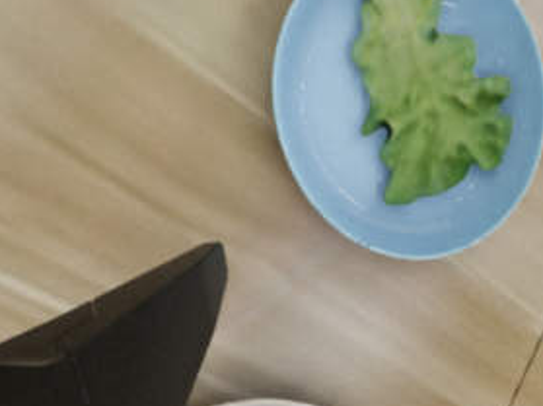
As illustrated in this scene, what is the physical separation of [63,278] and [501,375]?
30.1 centimetres

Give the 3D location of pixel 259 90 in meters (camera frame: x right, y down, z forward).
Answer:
(-0.004, -0.067, 0.264)

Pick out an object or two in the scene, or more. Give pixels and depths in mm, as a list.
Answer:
- green lettuce [436,90]: 274 mm
- blue plate [337,175]: 276 mm

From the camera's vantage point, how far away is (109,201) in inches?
9.88

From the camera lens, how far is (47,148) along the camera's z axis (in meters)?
0.242

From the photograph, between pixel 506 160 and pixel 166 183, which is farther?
pixel 506 160

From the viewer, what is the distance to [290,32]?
0.799ft

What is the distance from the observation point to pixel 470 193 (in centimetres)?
29.7

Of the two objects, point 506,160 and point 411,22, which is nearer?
point 411,22

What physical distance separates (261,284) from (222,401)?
0.222ft

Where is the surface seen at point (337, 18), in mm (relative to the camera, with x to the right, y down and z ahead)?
(43, -114, 267)

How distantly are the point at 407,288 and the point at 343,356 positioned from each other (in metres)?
0.061

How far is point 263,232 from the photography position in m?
0.272

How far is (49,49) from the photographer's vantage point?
238mm

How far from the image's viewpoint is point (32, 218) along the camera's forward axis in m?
0.243

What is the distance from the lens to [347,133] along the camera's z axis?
0.275 metres

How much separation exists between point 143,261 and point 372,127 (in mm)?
150

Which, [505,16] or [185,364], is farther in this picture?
[505,16]
